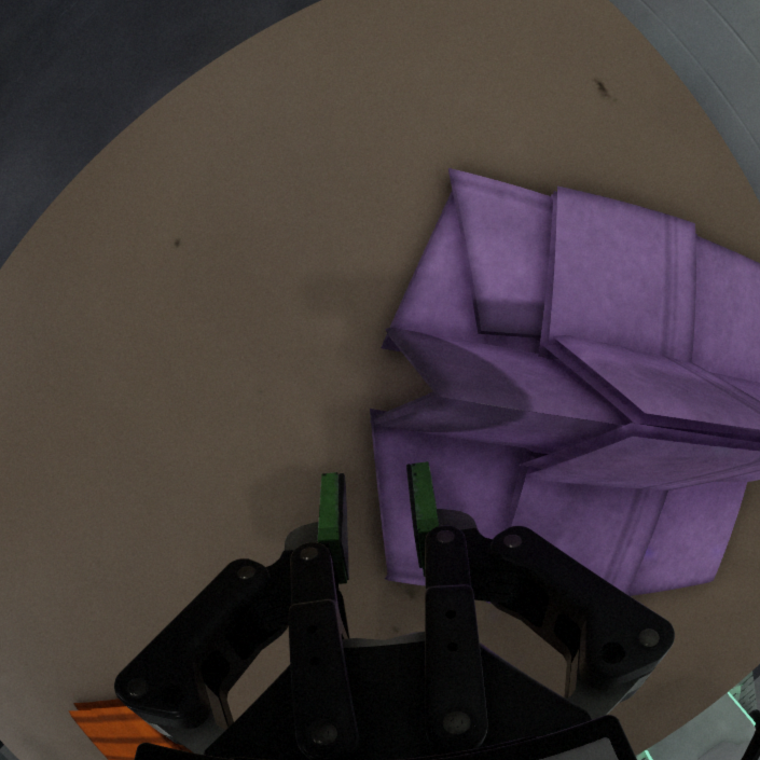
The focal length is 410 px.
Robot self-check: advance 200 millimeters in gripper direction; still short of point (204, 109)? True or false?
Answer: false
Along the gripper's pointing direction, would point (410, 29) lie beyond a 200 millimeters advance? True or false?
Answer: false
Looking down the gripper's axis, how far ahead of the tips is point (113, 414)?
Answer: 46 millimeters
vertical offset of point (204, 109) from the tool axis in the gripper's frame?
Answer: 169 millimeters up
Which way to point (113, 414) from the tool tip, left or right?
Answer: left
